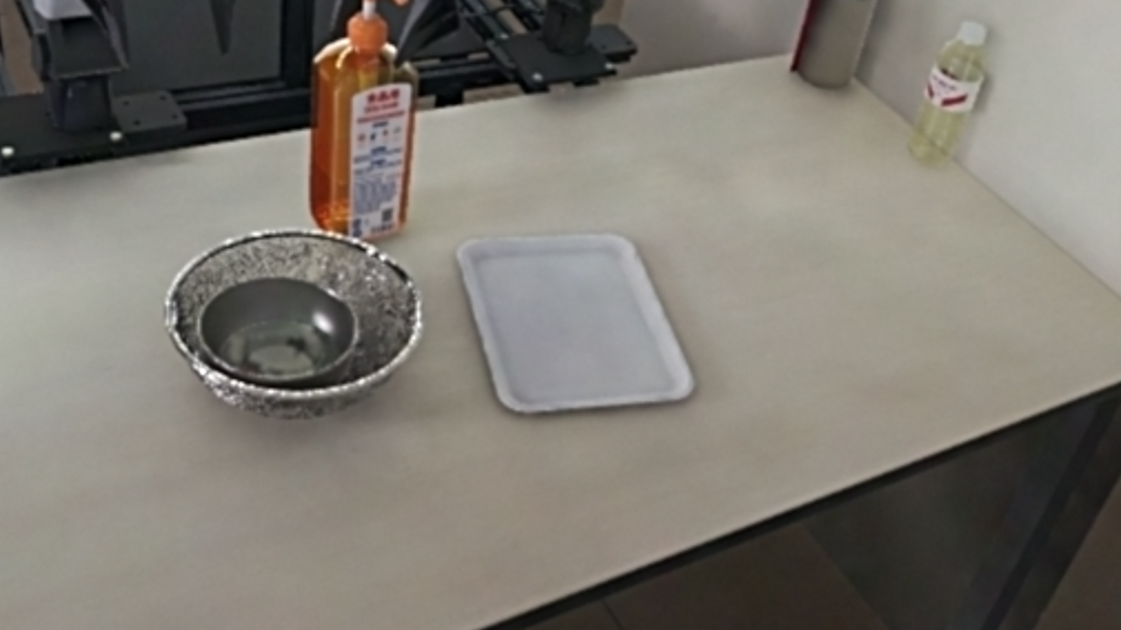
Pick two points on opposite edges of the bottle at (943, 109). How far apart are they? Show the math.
Actual size ~ 19.4 cm
Edge pixels: (923, 163), (976, 24)
Size in pixels = sqrt((976 - 923)**2 + (163 - 24)**2) = 149 px
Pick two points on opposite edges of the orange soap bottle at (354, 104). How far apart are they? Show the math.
Actual size ~ 10.0 cm
Edge pixels: (310, 101), (414, 109)
Size in pixels = sqrt((414 - 310)**2 + (109 - 101)**2) = 104 px
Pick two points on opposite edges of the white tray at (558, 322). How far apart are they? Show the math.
Actual size ~ 19.3 cm
Edge pixels: (477, 328), (663, 312)
Size in pixels = sqrt((663 - 477)**2 + (328 - 312)**2) = 187 px
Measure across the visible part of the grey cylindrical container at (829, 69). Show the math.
Actual size ~ 8.7 cm
Edge pixels: (803, 17), (865, 36)
Size in pixels = sqrt((865 - 803)**2 + (36 - 17)**2) = 65 px
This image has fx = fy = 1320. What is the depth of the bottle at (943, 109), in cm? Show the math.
Depth = focal length * actual size / size in pixels = 1320 * 19.4 / 149 = 171.9 cm
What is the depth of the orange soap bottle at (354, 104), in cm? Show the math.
Depth = focal length * actual size / size in pixels = 1320 * 10.0 / 104 = 126.9 cm
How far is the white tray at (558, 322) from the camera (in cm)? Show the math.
Depth = focal length * actual size / size in pixels = 1320 * 19.3 / 187 = 136.2 cm
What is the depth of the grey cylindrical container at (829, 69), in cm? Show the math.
Depth = focal length * actual size / size in pixels = 1320 * 8.7 / 65 = 176.7 cm
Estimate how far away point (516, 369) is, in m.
1.262
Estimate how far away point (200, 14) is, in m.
1.653
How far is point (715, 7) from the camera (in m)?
2.114
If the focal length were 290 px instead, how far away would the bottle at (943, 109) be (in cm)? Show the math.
Depth = focal length * actual size / size in pixels = 290 * 19.4 / 149 = 37.8 cm
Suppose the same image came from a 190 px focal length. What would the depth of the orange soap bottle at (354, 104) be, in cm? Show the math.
Depth = focal length * actual size / size in pixels = 190 * 10.0 / 104 = 18.3 cm
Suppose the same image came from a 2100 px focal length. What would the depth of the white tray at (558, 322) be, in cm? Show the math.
Depth = focal length * actual size / size in pixels = 2100 * 19.3 / 187 = 216.7 cm
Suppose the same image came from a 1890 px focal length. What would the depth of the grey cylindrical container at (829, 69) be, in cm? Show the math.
Depth = focal length * actual size / size in pixels = 1890 * 8.7 / 65 = 253.0 cm
